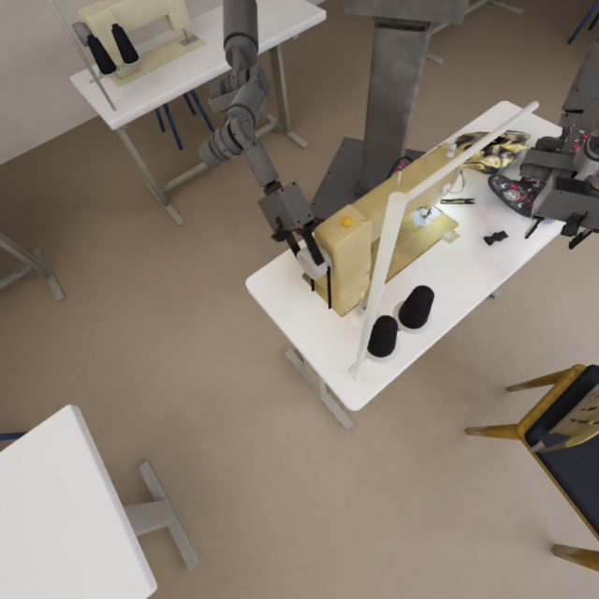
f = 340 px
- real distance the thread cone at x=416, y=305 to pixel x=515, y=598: 1.2 m
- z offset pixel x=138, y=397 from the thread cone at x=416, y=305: 0.9 m
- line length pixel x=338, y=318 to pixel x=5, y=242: 1.8 m
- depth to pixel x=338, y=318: 0.9 m
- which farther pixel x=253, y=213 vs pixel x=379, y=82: Pixel x=253, y=213
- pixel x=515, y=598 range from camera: 1.2 m
